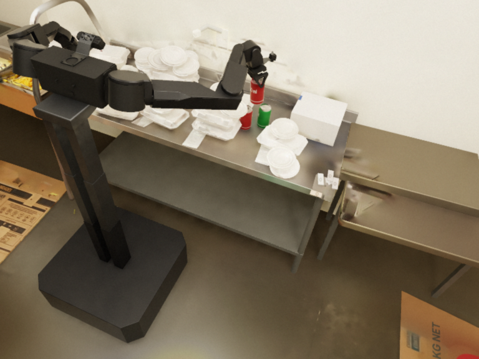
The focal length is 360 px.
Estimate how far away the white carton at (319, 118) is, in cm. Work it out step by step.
Real size ≈ 24.9 cm
Edge pixels: (292, 110), (340, 125)
Size in pixels = √((340 - 292)² + (125 - 110)²) = 50 px
Distance = focal length × real size / size in pixels = 360 × 24.9 / 50 = 179.3 cm
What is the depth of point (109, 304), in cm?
176.5
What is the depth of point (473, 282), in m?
2.277
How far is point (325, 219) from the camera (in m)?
2.540
